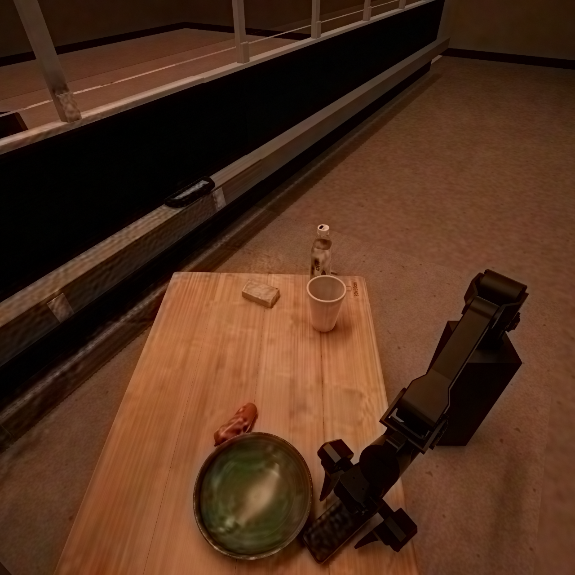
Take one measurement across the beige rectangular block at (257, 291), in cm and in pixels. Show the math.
Real size ≈ 10.1 cm
Opposite edges: (244, 286), (276, 299)
Apparent size = √((276 − 244)² + (299 − 286)²) = 35 px
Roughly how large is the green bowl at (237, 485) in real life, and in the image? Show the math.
Real size ≈ 20.8 cm
Opposite edges: (199, 470), (305, 522)
Apparent size = √((305 − 199)² + (522 − 470)²) = 118 px
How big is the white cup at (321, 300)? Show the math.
Real size ≈ 14.4 cm
Opposite edges: (313, 326), (331, 275)
Apparent size = √((331 − 313)² + (326 − 275)²) = 54 px
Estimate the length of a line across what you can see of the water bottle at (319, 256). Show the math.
Real size ≈ 5.9 cm
Opposite edges: (310, 256), (331, 258)
Apparent size = √((331 − 310)² + (258 − 256)²) = 21 px
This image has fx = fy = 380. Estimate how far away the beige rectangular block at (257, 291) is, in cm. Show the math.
Distance from the camera = focal length × real size / apparent size = 380 × 10.1 / 35 = 109.7 cm
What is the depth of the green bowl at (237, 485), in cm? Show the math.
Distance from the camera = focal length × real size / apparent size = 380 × 20.8 / 118 = 67.0 cm
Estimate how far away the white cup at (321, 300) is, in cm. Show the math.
Distance from the camera = focal length × real size / apparent size = 380 × 14.4 / 54 = 101.3 cm
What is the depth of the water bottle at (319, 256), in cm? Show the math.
Distance from the camera = focal length × real size / apparent size = 380 × 5.9 / 21 = 106.8 cm
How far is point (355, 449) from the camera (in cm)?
76.6
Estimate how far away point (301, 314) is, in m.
1.047
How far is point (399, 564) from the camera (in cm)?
62.4
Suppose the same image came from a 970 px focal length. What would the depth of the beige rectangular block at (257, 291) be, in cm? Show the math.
Distance from the camera = focal length × real size / apparent size = 970 × 10.1 / 35 = 279.9 cm
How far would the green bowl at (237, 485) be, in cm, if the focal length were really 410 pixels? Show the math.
Distance from the camera = focal length × real size / apparent size = 410 × 20.8 / 118 = 72.3 cm
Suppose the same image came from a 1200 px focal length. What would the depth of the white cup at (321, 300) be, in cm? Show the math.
Distance from the camera = focal length × real size / apparent size = 1200 × 14.4 / 54 = 320.0 cm
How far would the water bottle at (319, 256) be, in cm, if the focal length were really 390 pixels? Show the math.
Distance from the camera = focal length × real size / apparent size = 390 × 5.9 / 21 = 109.6 cm
